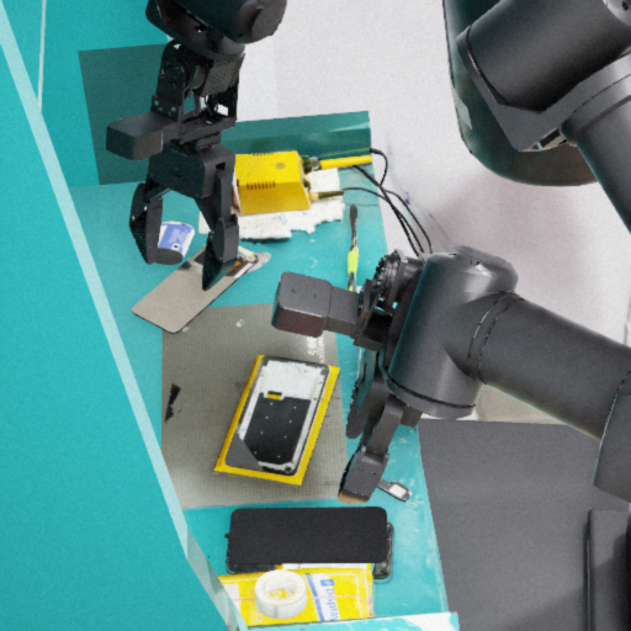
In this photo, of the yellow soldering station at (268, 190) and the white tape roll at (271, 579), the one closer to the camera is the white tape roll.
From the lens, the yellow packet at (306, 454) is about 1.86 meters away.
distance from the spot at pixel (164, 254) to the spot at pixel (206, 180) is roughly 0.18 meters
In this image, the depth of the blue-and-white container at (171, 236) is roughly 2.09 meters.
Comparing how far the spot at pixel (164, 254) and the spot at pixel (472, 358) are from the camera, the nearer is the spot at pixel (472, 358).
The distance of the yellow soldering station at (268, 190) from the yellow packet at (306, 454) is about 0.39 meters.
